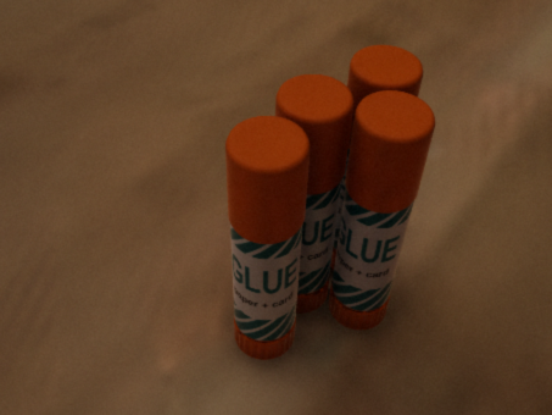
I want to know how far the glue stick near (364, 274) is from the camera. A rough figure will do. In camera coordinates, the glue stick near (364, 274) has a depth of 19 centimeters.
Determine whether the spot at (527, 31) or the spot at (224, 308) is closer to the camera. When the spot at (527, 31) and the spot at (224, 308) are compared by distance to the camera, the closer is the spot at (224, 308).
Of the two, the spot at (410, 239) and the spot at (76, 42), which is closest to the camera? From the camera's viewpoint, the closer of the spot at (410, 239) and the spot at (76, 42) is the spot at (410, 239).
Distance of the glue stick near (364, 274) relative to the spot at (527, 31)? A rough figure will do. A string stretched from the spot at (527, 31) to the glue stick near (364, 274) would measure 21 centimeters.
